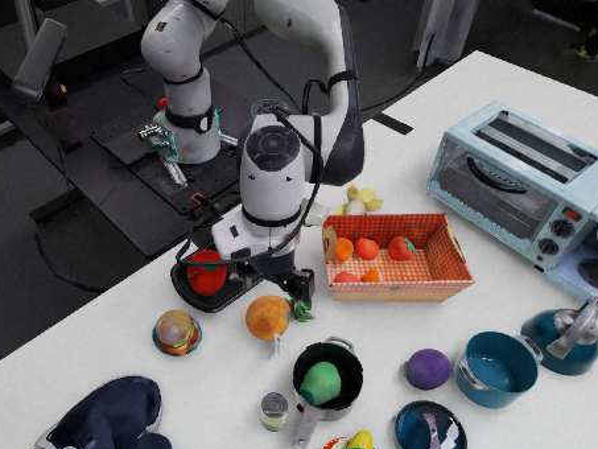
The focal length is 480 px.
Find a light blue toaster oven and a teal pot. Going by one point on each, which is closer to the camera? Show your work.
Light blue toaster oven: pixel (588, 238), depth ≈ 100.0 cm
Teal pot: pixel (514, 366), depth ≈ 86.3 cm
Depths: 86.3 < 100.0
Answer: teal pot
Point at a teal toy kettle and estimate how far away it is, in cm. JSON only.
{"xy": [574, 357], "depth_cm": 84.4}
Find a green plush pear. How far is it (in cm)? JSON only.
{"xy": [322, 390], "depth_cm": 81.2}
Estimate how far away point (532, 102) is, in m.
1.418
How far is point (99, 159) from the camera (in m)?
1.370
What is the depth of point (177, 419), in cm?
84.4
